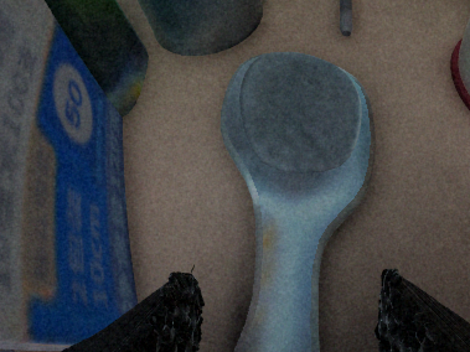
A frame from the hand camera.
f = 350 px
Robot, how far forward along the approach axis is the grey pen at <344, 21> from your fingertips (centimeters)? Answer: Roughly 14.7 centimeters.
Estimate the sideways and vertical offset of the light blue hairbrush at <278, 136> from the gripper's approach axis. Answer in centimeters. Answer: Shift 0.4 centimeters to the left and 1.5 centimeters up.
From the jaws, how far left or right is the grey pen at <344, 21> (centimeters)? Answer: Looks like 3.4 centimeters to the right.
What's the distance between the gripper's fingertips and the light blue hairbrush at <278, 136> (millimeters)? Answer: About 76 millimeters.
